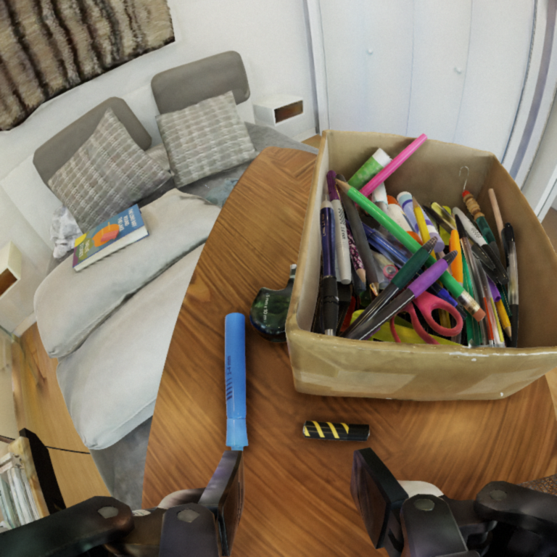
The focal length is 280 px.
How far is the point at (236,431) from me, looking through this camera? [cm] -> 18.2 centimeters or so.
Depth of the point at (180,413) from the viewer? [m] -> I'd say 0.208 meters.
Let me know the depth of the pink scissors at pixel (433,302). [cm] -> Maybe 17.8 centimeters.
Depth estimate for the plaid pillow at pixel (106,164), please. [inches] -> It's roughly 40.5 inches from the lens.
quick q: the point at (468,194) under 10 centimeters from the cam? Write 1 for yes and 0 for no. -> 0
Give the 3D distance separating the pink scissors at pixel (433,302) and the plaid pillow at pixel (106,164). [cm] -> They're about 135.8 centimeters apart.
